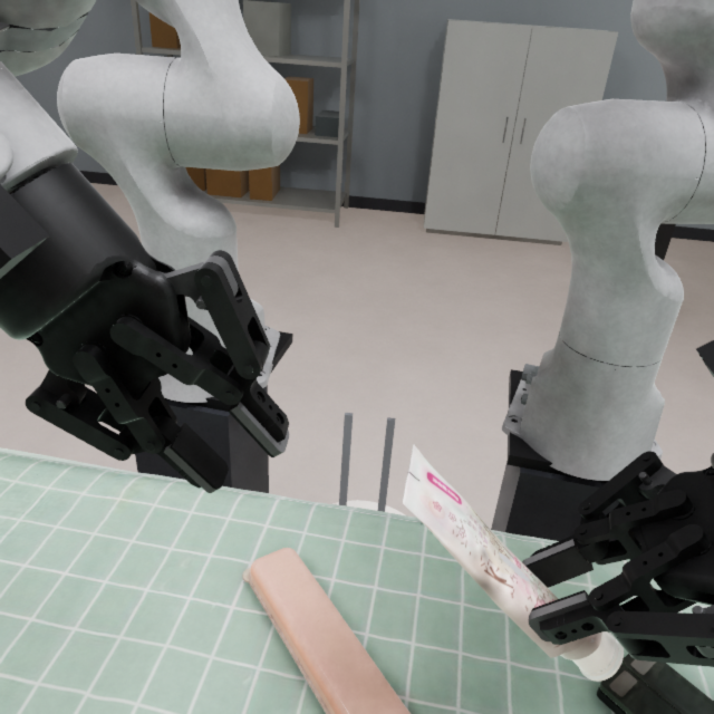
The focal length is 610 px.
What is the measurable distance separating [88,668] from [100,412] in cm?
26.0

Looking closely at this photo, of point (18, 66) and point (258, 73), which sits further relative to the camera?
point (258, 73)

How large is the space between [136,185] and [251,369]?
444 millimetres

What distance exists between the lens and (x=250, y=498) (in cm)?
63.7

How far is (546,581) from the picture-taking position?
0.378 metres

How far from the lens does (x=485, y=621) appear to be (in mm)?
523

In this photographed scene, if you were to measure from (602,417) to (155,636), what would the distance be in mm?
488

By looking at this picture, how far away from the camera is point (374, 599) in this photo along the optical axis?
0.536 metres

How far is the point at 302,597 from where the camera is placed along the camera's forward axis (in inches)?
19.91

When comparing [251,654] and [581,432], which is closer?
[251,654]

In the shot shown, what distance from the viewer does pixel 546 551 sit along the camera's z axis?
0.373m

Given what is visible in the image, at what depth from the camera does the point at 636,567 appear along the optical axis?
0.317 meters

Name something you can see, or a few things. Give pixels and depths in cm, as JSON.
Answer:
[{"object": "white toothpaste tube", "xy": [514, 601], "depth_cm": 34.2}, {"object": "pink long case", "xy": [325, 656], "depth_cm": 46.1}]

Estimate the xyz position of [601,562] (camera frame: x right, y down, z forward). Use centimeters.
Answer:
(14.8, 12.4, 36.7)

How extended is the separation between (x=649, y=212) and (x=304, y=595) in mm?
451

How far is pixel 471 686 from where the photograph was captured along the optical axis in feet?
1.548

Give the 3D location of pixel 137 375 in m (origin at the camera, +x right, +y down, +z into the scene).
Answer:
(-0.109, 0.009, 0.302)

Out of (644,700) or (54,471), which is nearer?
(644,700)
